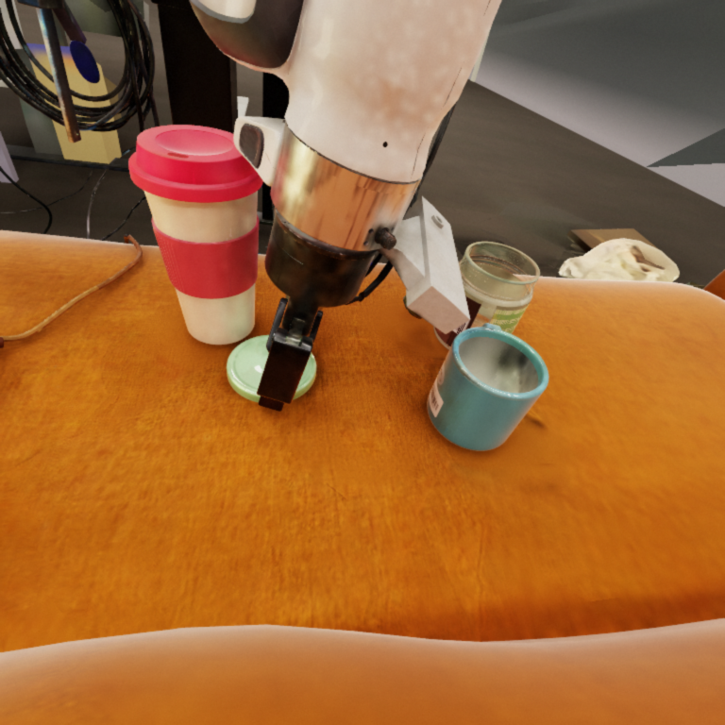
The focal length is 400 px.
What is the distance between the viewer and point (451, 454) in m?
0.357

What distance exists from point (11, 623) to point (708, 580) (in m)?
0.496

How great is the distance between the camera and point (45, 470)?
0.953ft

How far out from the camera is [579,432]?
402mm

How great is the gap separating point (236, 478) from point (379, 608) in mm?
140

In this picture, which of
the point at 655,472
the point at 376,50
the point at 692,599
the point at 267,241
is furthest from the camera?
the point at 267,241

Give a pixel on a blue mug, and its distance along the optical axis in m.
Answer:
(465, 393), 0.321 m

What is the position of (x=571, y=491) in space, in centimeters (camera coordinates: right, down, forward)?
(18.7, 11.5, 35.4)

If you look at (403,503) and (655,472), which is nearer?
(403,503)

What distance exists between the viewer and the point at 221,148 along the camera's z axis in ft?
0.994

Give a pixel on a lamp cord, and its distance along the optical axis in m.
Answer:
(65, 308), 0.384 m

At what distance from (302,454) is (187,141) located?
0.861 feet

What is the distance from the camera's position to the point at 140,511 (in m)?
0.282

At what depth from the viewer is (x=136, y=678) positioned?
0.312 feet

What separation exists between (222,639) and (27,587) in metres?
0.202

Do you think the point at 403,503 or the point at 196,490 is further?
the point at 403,503

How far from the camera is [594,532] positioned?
33.1 centimetres

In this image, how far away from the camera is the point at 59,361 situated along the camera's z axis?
360 millimetres

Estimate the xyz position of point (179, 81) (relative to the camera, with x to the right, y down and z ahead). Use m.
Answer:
(-0.239, -0.367, 0.518)
